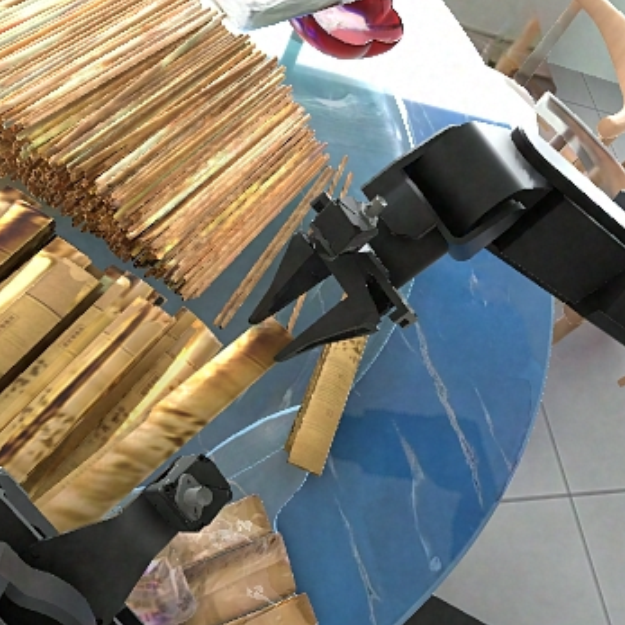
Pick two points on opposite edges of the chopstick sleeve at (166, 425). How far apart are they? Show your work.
Physical span ≈ 3.3 cm
Edge pixels: (152, 407), (183, 445)
Apparent span = √((183 - 152)² + (445 - 407)²) = 49 px
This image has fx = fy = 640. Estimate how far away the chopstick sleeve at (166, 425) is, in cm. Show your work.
Depth = focal length · physical span / apparent span = 640 · 3.3 / 49 = 43.1 cm
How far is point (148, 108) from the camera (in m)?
0.583
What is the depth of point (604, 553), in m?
1.717
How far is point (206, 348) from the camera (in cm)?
55.9
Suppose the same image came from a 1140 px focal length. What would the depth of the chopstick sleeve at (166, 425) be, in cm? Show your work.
Depth = focal length · physical span / apparent span = 1140 · 3.3 / 49 = 76.8 cm
